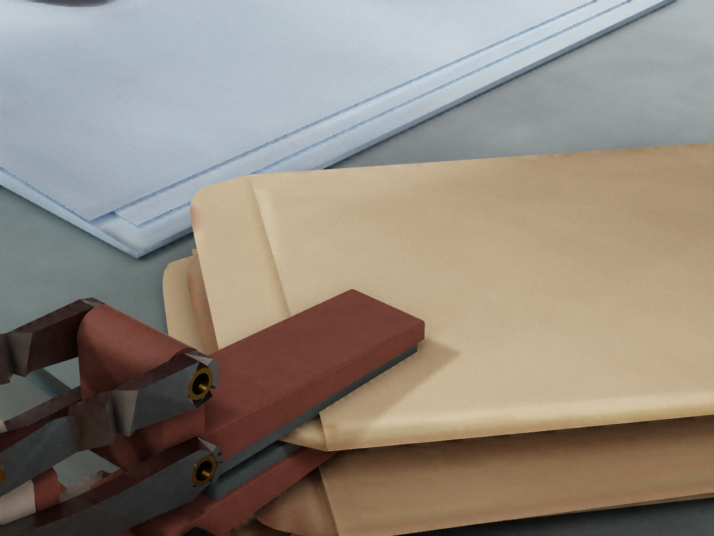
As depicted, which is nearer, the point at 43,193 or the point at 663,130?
the point at 43,193

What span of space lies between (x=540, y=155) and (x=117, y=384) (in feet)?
0.562

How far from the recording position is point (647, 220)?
0.417 metres

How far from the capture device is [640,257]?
0.401 metres

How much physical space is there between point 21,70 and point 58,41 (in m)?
0.023

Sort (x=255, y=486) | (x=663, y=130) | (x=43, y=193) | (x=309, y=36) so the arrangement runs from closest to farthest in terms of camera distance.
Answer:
(x=255, y=486), (x=43, y=193), (x=663, y=130), (x=309, y=36)

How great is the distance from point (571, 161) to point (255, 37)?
5.59 inches

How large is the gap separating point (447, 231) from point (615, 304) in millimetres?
48

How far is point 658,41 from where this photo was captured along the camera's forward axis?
0.561 m

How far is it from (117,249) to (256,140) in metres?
0.061

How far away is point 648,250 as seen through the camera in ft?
1.324

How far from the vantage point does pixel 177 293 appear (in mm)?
428

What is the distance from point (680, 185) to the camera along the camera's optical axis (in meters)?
0.433

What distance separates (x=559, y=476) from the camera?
0.354m

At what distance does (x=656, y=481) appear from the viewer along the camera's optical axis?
0.353m

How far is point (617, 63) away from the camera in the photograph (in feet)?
1.795

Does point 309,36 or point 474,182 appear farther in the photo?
point 309,36

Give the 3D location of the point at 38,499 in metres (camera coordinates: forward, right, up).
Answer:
(0.289, -0.052, -0.038)

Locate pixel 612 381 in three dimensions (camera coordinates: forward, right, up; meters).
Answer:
(0.356, 0.052, -0.023)

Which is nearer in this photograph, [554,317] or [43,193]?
[554,317]

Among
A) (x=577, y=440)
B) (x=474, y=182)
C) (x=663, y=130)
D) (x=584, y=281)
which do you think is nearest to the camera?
(x=577, y=440)

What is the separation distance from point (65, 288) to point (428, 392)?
4.80 inches

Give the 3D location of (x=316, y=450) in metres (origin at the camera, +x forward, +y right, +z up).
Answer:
(0.347, -0.008, -0.036)
